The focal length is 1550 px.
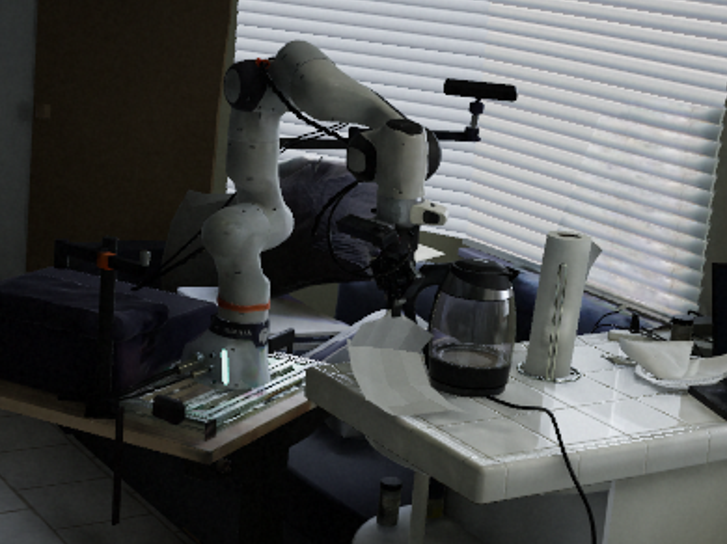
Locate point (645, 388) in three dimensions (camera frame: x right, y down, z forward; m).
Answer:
(0.550, 0.227, 3.029)

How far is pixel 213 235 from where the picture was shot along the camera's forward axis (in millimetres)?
3171

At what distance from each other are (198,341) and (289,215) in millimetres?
336

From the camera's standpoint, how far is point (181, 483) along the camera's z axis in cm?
443.8

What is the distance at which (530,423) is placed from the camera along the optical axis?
2.772m

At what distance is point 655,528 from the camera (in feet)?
9.160

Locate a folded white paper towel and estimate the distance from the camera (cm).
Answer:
(655, 362), 305.6 cm

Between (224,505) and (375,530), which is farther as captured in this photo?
(224,505)

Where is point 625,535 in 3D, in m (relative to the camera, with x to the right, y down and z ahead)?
(0.463, 0.467, 2.756)

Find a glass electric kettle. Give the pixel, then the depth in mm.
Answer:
[485, 332], 2841 mm

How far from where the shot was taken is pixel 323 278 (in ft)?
14.683

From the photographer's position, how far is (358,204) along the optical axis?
4403mm

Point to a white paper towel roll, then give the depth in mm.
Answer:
(580, 263), 2969 mm

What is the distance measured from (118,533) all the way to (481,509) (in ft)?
5.489

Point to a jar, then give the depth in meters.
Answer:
(388,496), 3.046 meters

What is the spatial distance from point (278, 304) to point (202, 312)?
3.709 feet

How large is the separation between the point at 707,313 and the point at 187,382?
140.8 centimetres

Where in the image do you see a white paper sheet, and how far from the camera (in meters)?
[390,375], 2.871 meters

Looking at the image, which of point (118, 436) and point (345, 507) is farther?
point (345, 507)

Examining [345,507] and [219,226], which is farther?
[345,507]

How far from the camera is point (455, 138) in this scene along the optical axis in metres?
3.697

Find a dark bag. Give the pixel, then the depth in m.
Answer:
(58, 310), 3.238 m

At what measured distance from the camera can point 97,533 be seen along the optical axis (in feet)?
14.408
